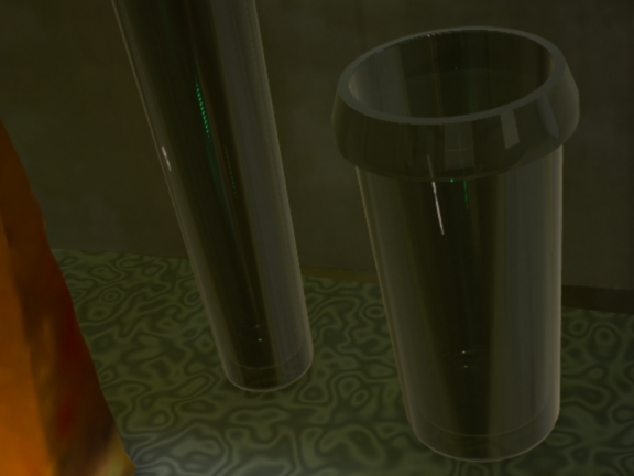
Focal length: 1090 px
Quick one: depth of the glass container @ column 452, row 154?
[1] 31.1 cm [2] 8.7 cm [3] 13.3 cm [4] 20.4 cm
1
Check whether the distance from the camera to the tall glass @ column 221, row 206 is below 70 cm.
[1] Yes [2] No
1
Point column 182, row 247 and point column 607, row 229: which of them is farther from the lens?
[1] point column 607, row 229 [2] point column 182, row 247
2
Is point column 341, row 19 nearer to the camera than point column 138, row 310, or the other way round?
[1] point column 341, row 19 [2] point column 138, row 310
1
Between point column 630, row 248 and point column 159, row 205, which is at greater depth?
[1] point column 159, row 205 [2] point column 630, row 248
1
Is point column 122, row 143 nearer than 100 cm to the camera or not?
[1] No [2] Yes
2
